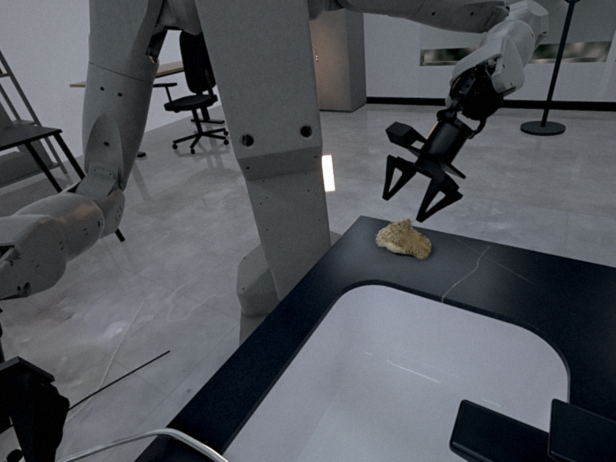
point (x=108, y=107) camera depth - 68.5 centimeters
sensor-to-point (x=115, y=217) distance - 75.5 centimeters
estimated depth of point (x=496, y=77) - 50.7 centimeters
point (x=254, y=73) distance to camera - 63.5 centimeters
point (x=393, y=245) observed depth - 58.9 centimeters
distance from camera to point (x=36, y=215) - 48.0 centimeters
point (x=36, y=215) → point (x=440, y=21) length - 83.5 centimeters
